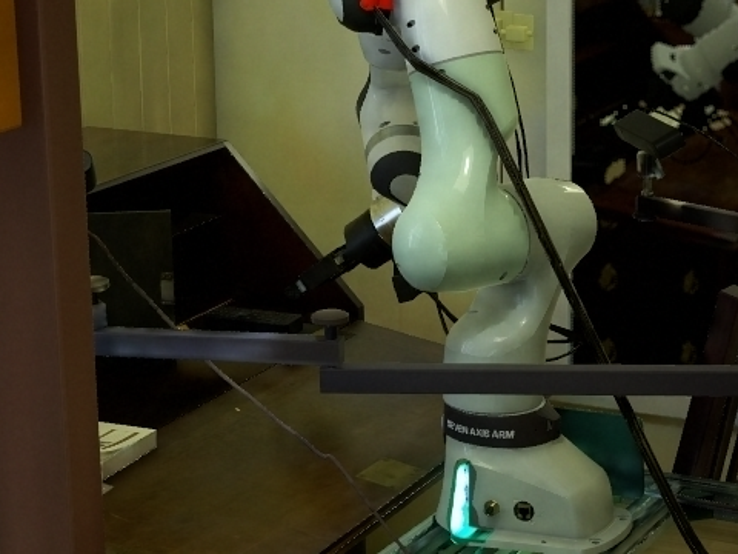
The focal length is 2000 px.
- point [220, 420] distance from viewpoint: 2.62 metres
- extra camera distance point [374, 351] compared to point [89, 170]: 0.91 metres
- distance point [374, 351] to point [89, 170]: 0.98 metres
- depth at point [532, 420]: 2.22 metres
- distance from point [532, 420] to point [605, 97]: 1.12 metres
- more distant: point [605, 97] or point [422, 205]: point [605, 97]
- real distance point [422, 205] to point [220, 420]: 0.59 metres
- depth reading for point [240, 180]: 3.08 metres
